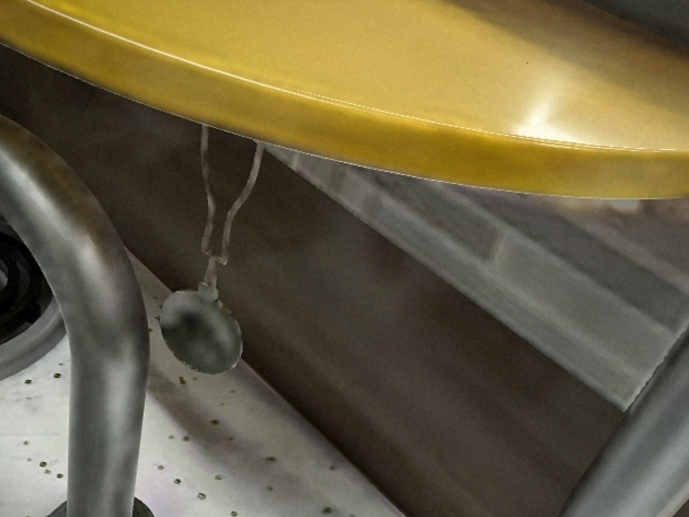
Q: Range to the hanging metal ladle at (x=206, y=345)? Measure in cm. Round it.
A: 30 centimetres.
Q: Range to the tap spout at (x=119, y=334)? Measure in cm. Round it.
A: 16 centimetres.
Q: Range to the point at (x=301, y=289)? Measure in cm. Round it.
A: 33 centimetres.
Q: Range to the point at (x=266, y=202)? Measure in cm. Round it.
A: 33 centimetres.
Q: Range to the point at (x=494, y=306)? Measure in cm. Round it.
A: 23 centimetres.
